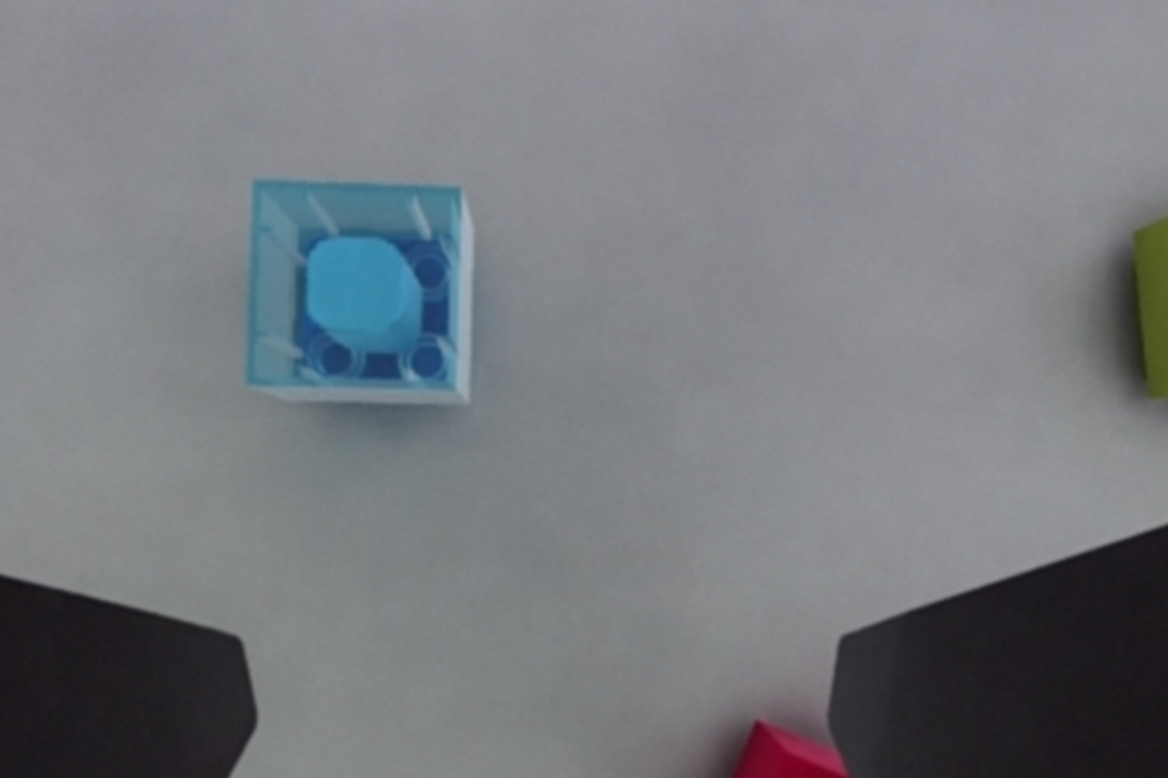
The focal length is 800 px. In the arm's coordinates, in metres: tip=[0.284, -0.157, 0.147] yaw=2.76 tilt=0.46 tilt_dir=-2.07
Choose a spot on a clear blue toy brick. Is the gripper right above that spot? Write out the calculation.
Clear blue toy brick: at (335, 258)
Spot straight below the gripper: (544, 600)
Offset right in the image ≈ -0.032 m
Offset up in the image ≈ 0.056 m
Image right, in the arm's axes = (cos(yaw), sin(yaw)) = (cos(2.76), sin(2.76)) = (-0.928, 0.372)
Image up, in the arm's axes = (-sin(yaw), cos(yaw)) = (-0.372, -0.928)
Move = offset right · image right + offset up · image up = -0.032 · (-0.928, 0.372) + 0.056 · (-0.372, -0.928) = (0.009, -0.064) m
New position = tip + move = (0.284, -0.157) + (0.009, -0.064) = (0.293, -0.221) m
Length of the move = √(0.009² + (-0.064)²) = 0.065 m
Lined up (within 0.02 m)? 0.065 ≥ 0.02, so no
